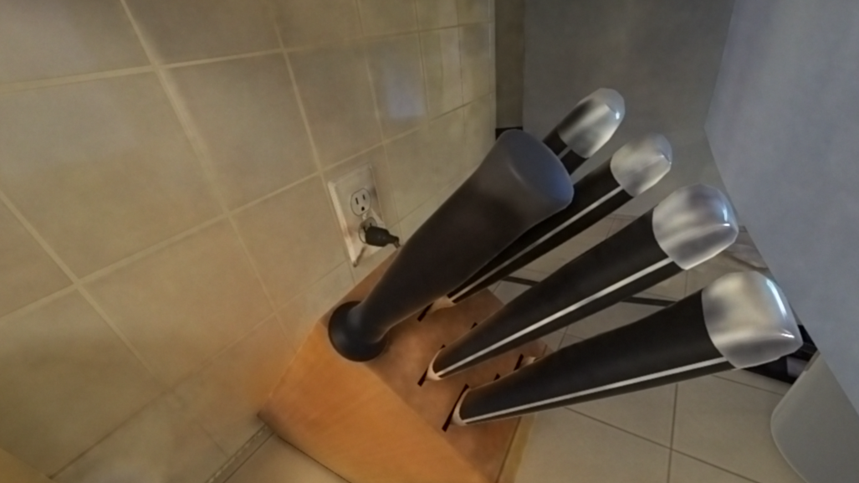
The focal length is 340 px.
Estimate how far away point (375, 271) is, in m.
0.195
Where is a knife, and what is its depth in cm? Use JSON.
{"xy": [693, 229], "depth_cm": 7.9}
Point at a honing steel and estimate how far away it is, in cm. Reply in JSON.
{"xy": [426, 275], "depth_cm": 10.5}
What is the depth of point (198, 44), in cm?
25.0
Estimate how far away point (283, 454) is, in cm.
34.4
